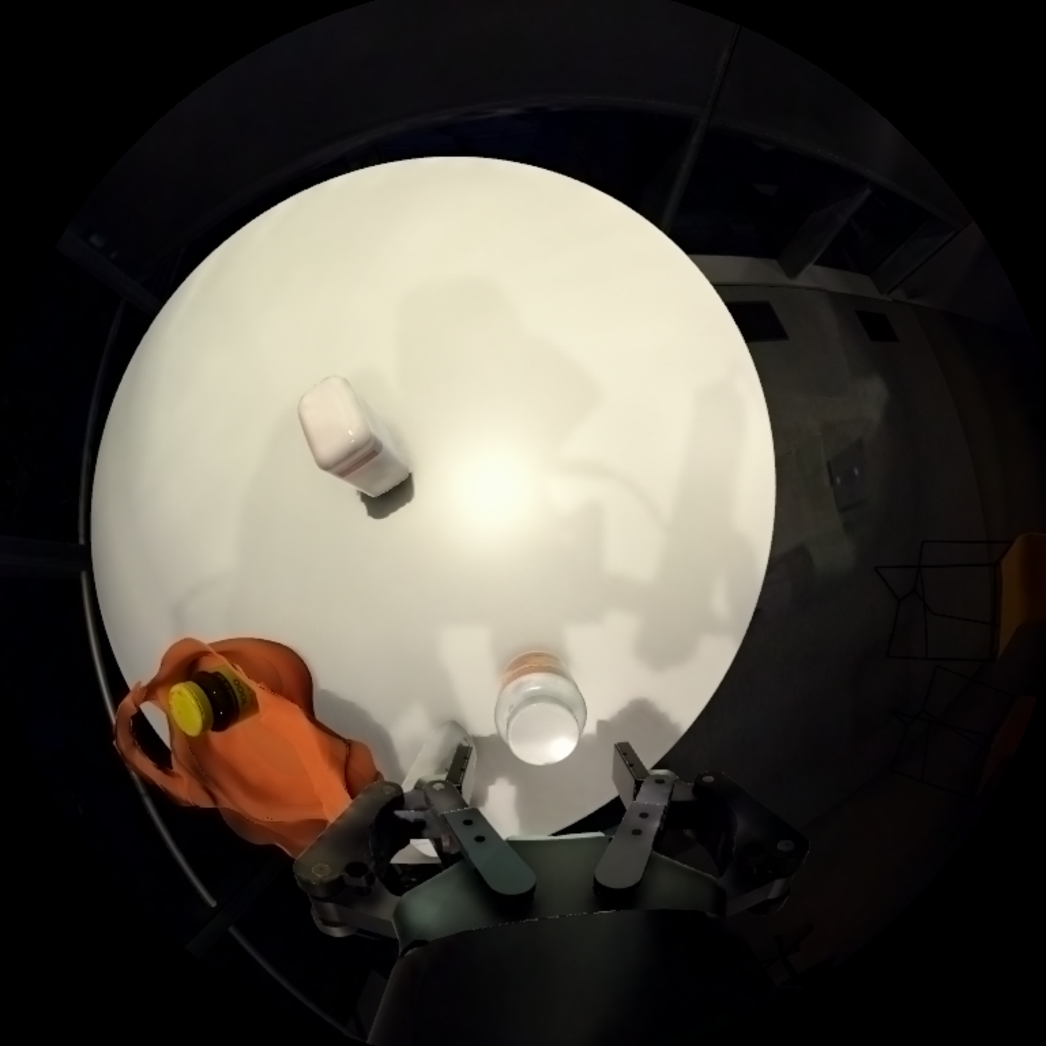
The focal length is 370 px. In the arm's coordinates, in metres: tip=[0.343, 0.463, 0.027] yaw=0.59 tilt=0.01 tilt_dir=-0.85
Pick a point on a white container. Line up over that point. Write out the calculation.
White container: pixel (337, 451)
Where the gripper would land: (541, 742)
Error right in the picture: about -0.120 m
Error up in the picture: about 0.161 m
Picture right, in the arm's axes = (cos(yaw), sin(yaw)) = (cos(0.59), sin(0.59)) = (0.831, 0.556)
Picture up, in the arm's axes = (-sin(yaw), cos(yaw)) = (-0.556, 0.831)
Move = error right * picture right + error up * picture up = -0.120 * (0.831, 0.556) + 0.161 * (-0.556, 0.831) = (-0.189, 0.067) m
Goal = tip + move = (0.343, 0.463) + (-0.189, 0.067) = (0.154, 0.530) m
Length of the move = sqrt((-0.189)^2 + 0.067^2) = 0.201 m
Already lined up (within 0.02 m)? 0.201 >= 0.02, so no
